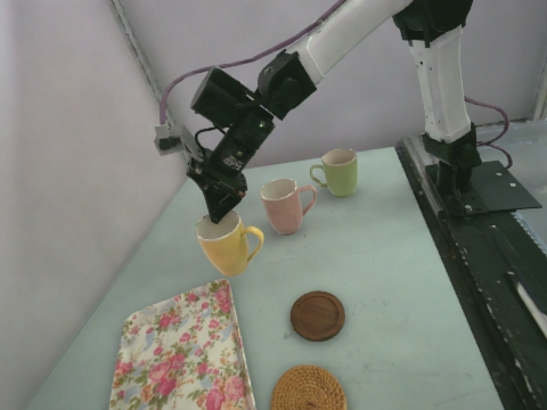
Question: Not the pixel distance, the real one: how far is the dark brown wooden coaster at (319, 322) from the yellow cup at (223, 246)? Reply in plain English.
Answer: The straight-line distance between the dark brown wooden coaster at (319, 322) and the yellow cup at (223, 246) is 7.9 inches.

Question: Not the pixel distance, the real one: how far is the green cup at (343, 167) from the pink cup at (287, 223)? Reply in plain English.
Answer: The straight-line distance between the green cup at (343, 167) and the pink cup at (287, 223) is 7.3 inches.

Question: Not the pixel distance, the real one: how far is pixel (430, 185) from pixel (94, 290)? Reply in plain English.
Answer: The straight-line distance between pixel (430, 185) and pixel (94, 290) is 31.8 inches.

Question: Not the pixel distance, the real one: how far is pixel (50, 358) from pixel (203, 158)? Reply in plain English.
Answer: The straight-line distance between pixel (50, 358) and pixel (203, 158) is 18.8 inches.

